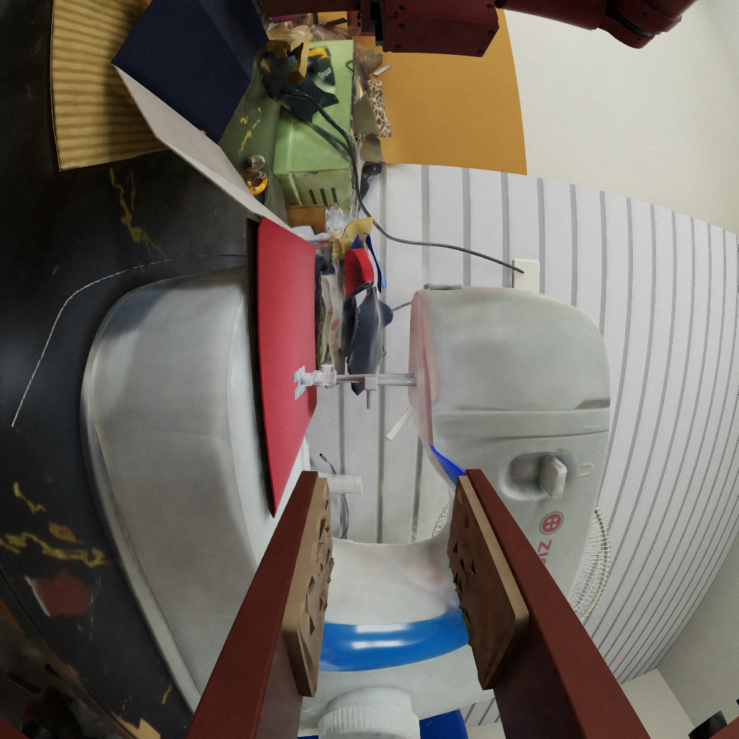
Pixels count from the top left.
1. Break down the path from the hand to the surface at (14, 346) into its three gripper-frame parts.
a) 14.4 cm to the left; 3.7 cm up; 2.8 cm forward b) 14.4 cm to the right; 3.7 cm up; 2.8 cm forward c) 14.4 cm to the left; 3.7 cm down; 2.8 cm forward d) 14.4 cm to the right; 3.7 cm down; 2.8 cm forward
a)
2. The surface at (112, 358): lateral and vertical shift needed to align the TCP?
a) 11.7 cm to the left; 2.3 cm down b) 11.7 cm to the right; 2.3 cm up c) 11.7 cm to the right; 2.3 cm down d) 11.7 cm to the left; 2.3 cm up
d)
3. I want to know the distance between the gripper fingertips and the surface at (68, 431).
a) 15.3 cm b) 7.8 cm c) 59.1 cm d) 30.1 cm
a)
